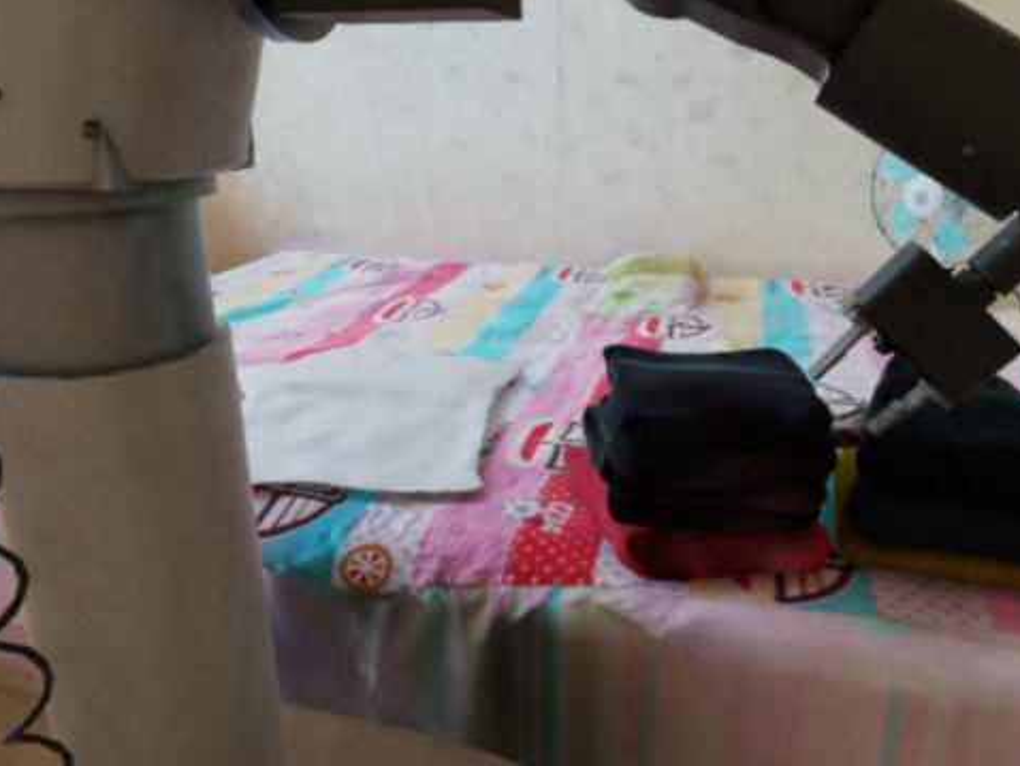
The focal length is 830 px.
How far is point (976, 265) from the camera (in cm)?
75.7
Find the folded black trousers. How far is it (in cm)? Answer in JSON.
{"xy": [735, 500], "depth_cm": 83.9}
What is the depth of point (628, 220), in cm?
226.6
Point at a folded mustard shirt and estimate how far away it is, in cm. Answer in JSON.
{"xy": [871, 555], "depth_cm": 87.3}
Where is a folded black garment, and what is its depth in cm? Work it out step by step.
Location: (779, 397)
Edges: (610, 393), (821, 399)
Size in the image = sqrt((821 - 610)^2 + (399 - 393)^2) = 211 px
Actual size: about 21.2 cm
Depth = focal length * actual size / size in the image = 830 * 21.2 / 211 = 83.4 cm
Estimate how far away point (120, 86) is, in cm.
46.5
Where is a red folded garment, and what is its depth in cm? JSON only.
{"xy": [775, 549], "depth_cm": 86.4}
